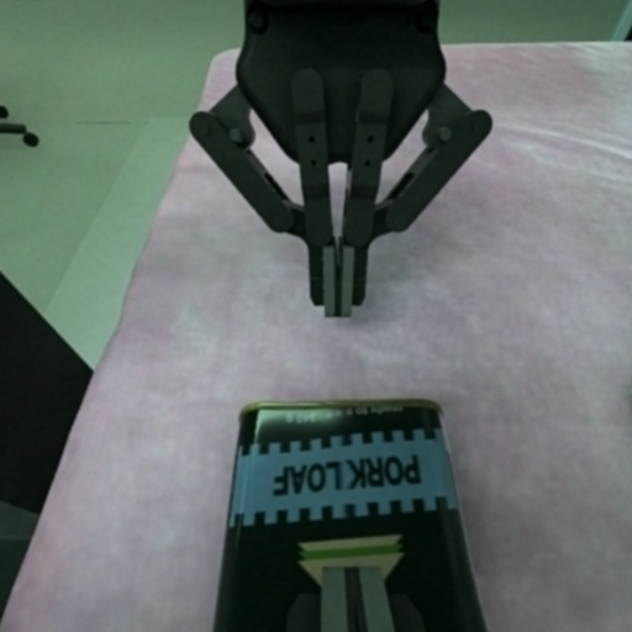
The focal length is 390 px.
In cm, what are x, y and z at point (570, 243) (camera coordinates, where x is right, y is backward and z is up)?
(19.1, -29.2, 5.4)

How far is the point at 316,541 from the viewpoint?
13.7cm

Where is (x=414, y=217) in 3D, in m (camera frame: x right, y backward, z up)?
(0.044, -0.174, 0.044)

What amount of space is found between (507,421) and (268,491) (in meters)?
0.136

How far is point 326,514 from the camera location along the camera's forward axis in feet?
0.466

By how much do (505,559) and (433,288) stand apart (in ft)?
0.516

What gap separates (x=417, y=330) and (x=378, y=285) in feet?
0.141

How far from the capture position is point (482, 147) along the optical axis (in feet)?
1.225

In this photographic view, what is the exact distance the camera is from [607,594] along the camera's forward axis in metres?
0.165

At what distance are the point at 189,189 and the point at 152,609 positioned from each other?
292 millimetres

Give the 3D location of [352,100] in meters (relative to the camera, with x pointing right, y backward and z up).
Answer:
(0.015, -0.156, 0.086)

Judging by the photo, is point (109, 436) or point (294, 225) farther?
point (109, 436)

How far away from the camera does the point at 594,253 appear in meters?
0.285

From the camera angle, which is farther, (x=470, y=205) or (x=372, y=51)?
(x=470, y=205)

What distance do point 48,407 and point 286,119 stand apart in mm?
349

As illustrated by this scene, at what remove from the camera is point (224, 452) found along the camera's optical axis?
8.01 inches

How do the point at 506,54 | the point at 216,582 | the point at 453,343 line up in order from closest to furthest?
the point at 216,582
the point at 453,343
the point at 506,54

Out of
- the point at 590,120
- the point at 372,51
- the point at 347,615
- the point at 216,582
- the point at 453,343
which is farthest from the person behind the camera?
the point at 590,120

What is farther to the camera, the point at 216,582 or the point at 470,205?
the point at 470,205

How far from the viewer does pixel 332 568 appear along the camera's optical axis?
3.54 inches

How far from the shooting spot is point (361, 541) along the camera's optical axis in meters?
0.137

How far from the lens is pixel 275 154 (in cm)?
37.0

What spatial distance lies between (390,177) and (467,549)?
0.292 m
